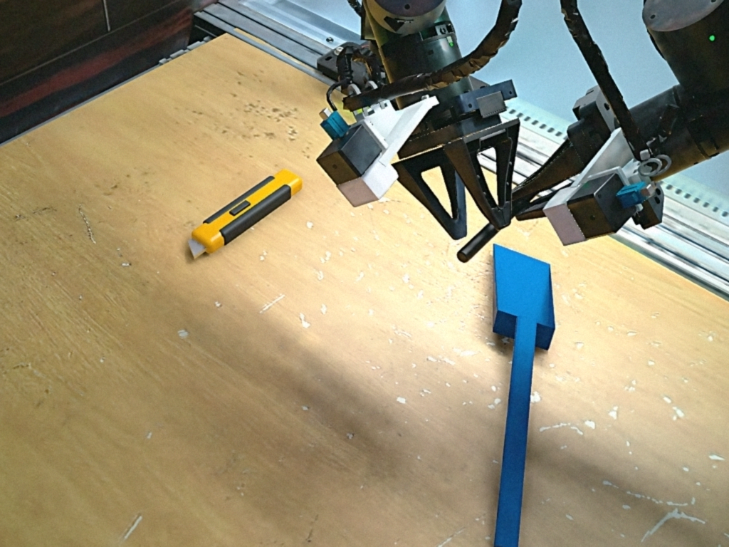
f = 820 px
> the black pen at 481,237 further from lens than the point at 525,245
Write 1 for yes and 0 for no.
0
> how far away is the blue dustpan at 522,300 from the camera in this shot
about 78.8 centimetres
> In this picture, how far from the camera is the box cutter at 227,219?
about 83.4 centimetres
